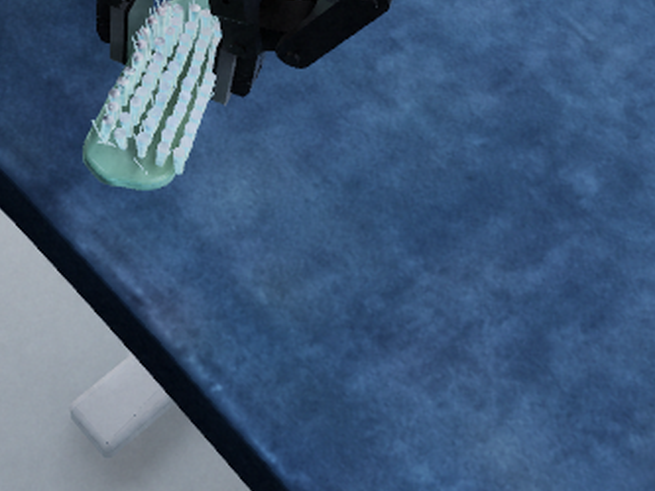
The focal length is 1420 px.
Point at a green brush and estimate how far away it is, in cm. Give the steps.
Location: (152, 116)
Endpoints: (124, 68), (208, 101)
Apparent size = √((208 − 124)² + (101 − 68)²) = 90 px
Actual size ≈ 3.2 cm
Depth = focal length × actual size ÷ apparent size = 1420 × 3.2 ÷ 90 = 50.5 cm
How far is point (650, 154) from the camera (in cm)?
57.7
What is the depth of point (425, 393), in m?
0.519
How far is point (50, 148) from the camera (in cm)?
55.9
